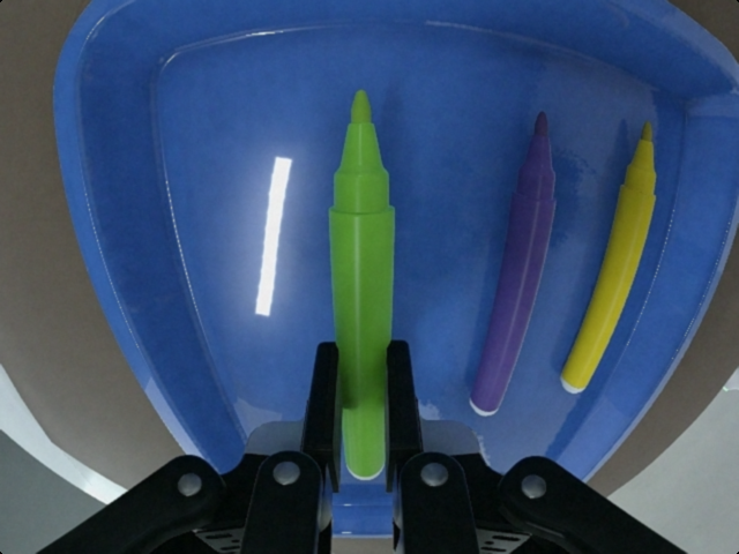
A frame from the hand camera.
[request] What's the depth to the green pen at (356, 178) in inches?
[reply] 2.5 in
[request] What's the depth to the yellow pen at (601, 313) in inches?
[reply] 4.2 in
[request] What's the depth to the purple pen at (535, 174) in inches?
[reply] 3.3 in
[request] What's the depth to pixel (527, 134) in inches?
[reply] 3.5 in
[request] What's the depth to pixel (674, 202) in inches?
[reply] 3.7 in
